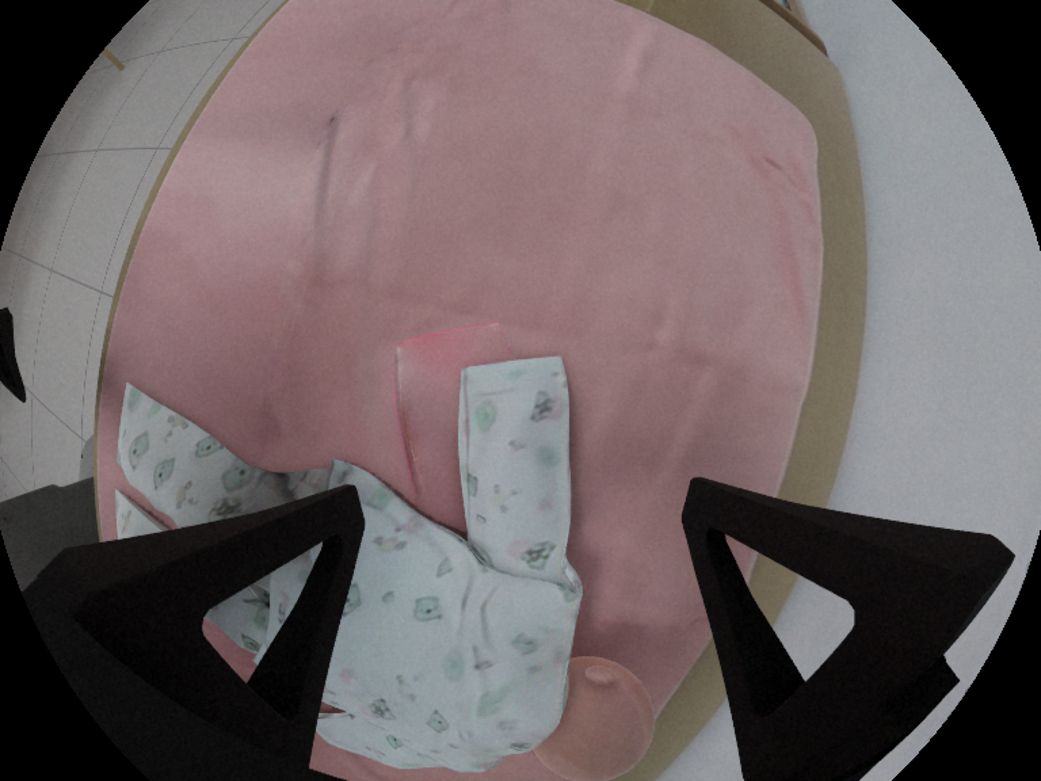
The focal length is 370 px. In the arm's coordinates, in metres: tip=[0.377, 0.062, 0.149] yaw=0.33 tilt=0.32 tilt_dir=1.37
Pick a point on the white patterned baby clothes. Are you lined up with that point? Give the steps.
White patterned baby clothes: pixel (460, 663)
Going straight down, the gripper lands at: (481, 423)
Error right in the picture ≈ -0.021 m
Error up in the picture ≈ -0.136 m
Picture right, in the arm's axes = (cos(yaw), sin(yaw)) = (cos(0.33), sin(0.33)) = (0.946, 0.324)
Picture up, in the arm's axes = (-sin(yaw), cos(yaw)) = (-0.324, 0.946)
Move = error right × picture right + error up × picture up = -0.021 × (0.946, 0.324) + (-0.136) × (-0.324, 0.946) = (0.024, -0.135) m
New position = tip + move = (0.377, 0.062) + (0.024, -0.135) = (0.401, -0.073) m
Distance to move = √(0.024² + (-0.135)²) = 0.137 m
Lined up (within 0.02 m)? 0.137 ≥ 0.02, so no
